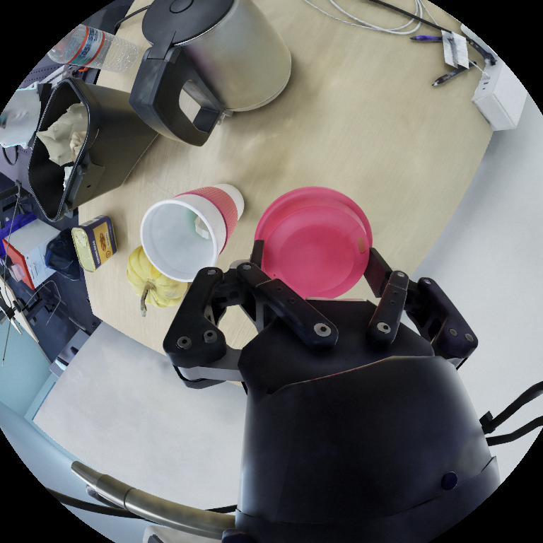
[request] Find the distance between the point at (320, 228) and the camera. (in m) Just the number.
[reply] 0.138
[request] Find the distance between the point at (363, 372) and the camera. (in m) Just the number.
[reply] 0.039
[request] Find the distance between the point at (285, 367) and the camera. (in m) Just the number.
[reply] 0.066
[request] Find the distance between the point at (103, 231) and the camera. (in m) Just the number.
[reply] 0.345
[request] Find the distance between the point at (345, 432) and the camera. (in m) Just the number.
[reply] 0.029
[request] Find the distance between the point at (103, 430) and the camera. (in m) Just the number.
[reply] 0.377
